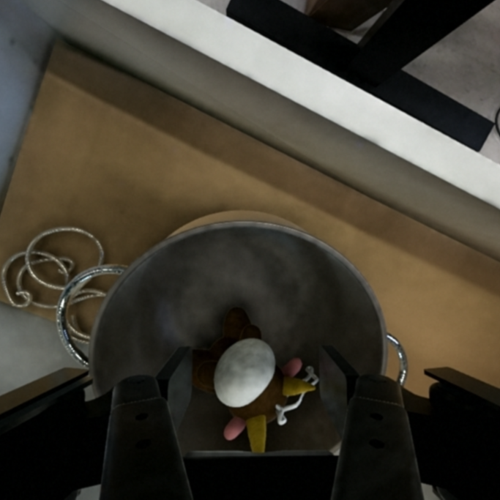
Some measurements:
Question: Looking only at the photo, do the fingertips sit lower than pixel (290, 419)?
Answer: No.

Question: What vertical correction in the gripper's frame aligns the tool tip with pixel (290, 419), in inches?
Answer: Move the gripper 1.3 inches down.

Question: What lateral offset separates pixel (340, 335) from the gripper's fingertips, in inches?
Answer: For pixel (340, 335): 1.8 inches right.

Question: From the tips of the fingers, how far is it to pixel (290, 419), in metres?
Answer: Distance is 0.043 metres.

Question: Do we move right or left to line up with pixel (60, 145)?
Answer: It's left for pixel (60, 145).

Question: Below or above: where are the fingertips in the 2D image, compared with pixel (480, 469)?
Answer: In the 2D image, the fingertips are above pixel (480, 469).

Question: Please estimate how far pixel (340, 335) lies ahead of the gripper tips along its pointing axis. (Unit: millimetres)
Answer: Looks like 24 millimetres.

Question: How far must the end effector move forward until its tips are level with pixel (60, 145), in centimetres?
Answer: I'd say 0.9 centimetres.

